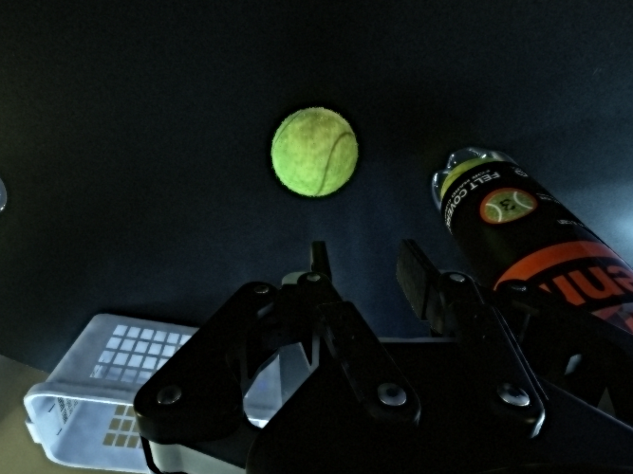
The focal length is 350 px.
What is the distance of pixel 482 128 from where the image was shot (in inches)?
12.21

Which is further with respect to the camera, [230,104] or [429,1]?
[230,104]

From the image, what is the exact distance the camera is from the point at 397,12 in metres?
0.253

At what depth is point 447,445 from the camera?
7.1cm

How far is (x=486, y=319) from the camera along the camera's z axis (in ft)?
0.324

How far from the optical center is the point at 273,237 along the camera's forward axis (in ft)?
1.226

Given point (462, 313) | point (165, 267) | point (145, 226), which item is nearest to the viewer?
point (462, 313)

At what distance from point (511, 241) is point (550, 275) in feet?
0.111

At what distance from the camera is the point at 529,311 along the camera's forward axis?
11.6 cm

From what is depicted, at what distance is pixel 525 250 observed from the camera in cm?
21.0

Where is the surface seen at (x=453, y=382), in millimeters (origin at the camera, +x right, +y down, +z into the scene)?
(32, 35, 86)

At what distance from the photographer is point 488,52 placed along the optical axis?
10.75 inches

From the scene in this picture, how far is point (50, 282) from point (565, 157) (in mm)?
562

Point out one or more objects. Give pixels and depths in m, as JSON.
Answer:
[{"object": "white container", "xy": [126, 342], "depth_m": 0.477}, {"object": "green ball", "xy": [325, 151], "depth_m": 0.248}]

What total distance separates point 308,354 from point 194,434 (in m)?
0.053

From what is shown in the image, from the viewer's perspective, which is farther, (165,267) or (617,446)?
(165,267)

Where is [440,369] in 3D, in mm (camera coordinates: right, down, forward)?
(31, 33, 90)

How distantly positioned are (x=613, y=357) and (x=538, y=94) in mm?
269
